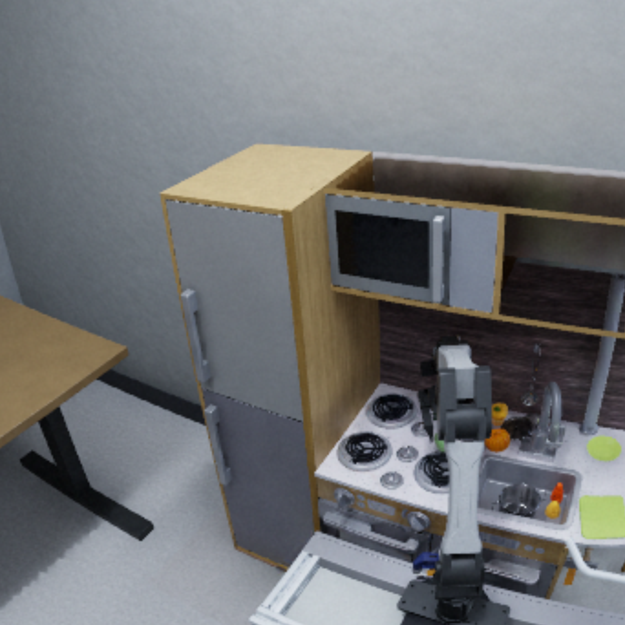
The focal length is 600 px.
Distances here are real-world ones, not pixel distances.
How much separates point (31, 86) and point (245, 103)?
974mm

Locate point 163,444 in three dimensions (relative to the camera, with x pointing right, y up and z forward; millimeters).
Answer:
(-559, -527, 2257)

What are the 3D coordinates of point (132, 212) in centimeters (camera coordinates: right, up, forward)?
(-61.0, 32.7, 195.6)

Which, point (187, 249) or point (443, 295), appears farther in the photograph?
point (187, 249)

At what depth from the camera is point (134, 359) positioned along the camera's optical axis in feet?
7.83

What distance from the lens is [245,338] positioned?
4.236ft

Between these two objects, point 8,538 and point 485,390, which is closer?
point 485,390

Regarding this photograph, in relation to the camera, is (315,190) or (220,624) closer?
(315,190)

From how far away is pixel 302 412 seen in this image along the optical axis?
1319 millimetres

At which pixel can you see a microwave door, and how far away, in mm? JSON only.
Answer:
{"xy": [381, 243], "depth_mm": 1153}

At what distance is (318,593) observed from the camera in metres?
1.13

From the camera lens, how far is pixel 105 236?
6.879 ft

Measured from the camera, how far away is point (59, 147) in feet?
6.54

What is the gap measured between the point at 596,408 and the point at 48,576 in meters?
1.66

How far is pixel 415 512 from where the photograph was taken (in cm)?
130.9

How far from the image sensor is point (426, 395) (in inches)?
55.02

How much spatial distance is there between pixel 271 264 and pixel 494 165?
51.4 cm

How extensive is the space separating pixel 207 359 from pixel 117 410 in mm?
1232
